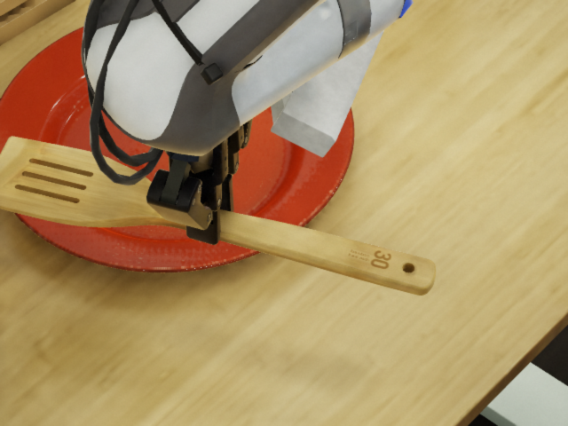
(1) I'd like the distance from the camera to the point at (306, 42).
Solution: Looks like 1.1 m.
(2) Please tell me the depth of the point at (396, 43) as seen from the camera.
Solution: That's 1.6 m.
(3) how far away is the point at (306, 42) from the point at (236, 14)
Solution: Estimated: 0.1 m.
